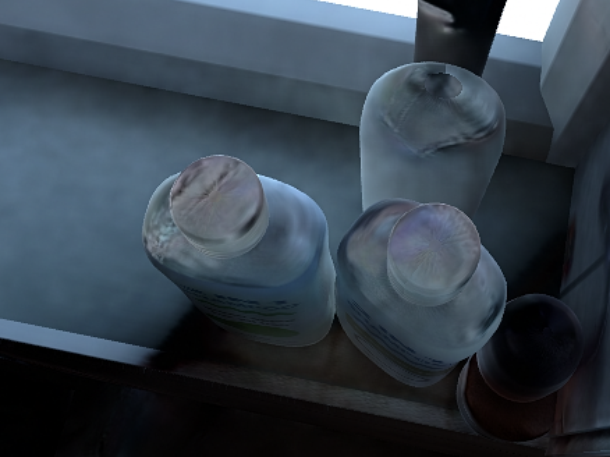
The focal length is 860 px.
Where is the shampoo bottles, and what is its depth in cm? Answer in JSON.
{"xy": [227, 218], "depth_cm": 27.0}
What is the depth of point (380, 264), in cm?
29.2
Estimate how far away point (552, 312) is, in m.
0.348
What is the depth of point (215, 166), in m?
0.276
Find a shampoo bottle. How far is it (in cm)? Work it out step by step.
Position in the image: (389, 304)
Edges: (359, 214), (470, 356)
Span in pixels = sqrt((470 - 359)**2 + (356 - 214)**2) = 180 px
True span ~ 6.3 cm
Distance = focal length * true span / span in pixels = 860 * 6.3 / 180 = 30.1 cm
